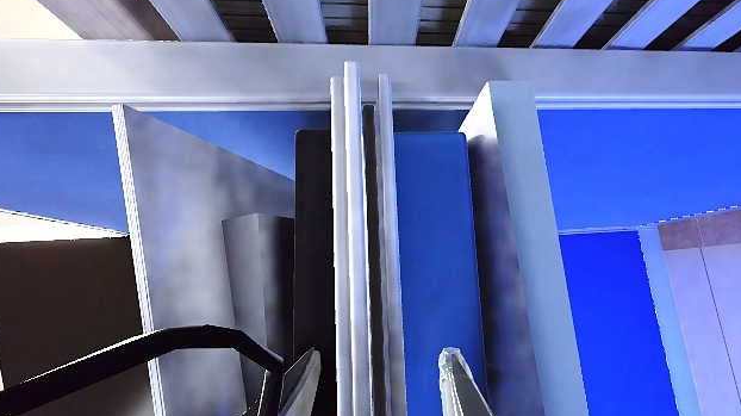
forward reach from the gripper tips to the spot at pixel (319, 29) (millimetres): 104
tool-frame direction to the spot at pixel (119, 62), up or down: up
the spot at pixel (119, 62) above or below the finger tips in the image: above
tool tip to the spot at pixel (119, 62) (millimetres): 189
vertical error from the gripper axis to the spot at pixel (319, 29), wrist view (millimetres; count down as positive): -117
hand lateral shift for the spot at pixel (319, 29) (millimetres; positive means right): -39
